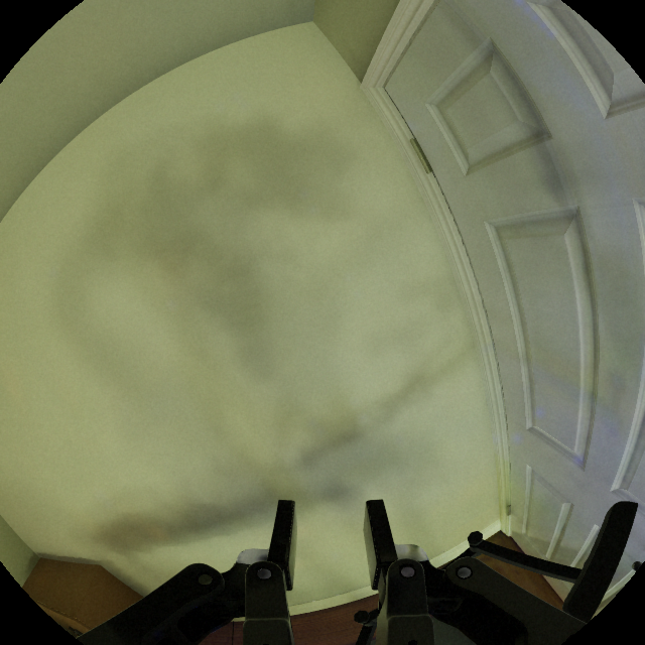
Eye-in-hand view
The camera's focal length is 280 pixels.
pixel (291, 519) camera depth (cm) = 9.1
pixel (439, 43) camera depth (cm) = 28.0
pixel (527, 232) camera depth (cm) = 39.5
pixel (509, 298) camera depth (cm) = 53.3
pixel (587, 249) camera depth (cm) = 27.8
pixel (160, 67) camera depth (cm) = 46.2
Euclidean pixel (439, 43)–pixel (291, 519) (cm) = 64.8
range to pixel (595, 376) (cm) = 33.7
